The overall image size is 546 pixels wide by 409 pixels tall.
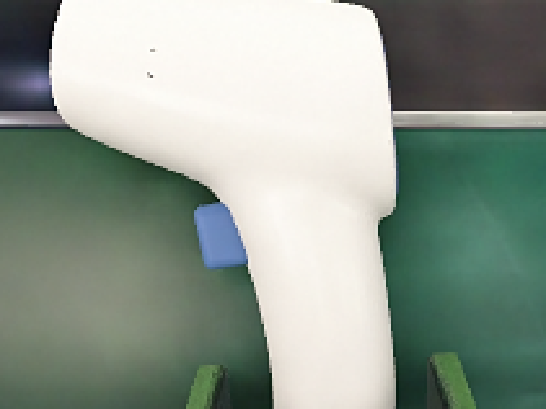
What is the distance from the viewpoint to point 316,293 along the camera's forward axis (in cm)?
13.3

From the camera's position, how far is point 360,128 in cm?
12.9

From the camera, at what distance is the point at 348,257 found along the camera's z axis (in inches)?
5.28

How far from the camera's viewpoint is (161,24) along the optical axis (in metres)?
0.136

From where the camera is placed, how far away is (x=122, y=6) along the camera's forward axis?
13.8 centimetres

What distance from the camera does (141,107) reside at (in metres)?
0.137

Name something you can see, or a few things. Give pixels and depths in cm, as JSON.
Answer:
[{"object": "thermometer", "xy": [306, 247], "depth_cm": 13.4}]
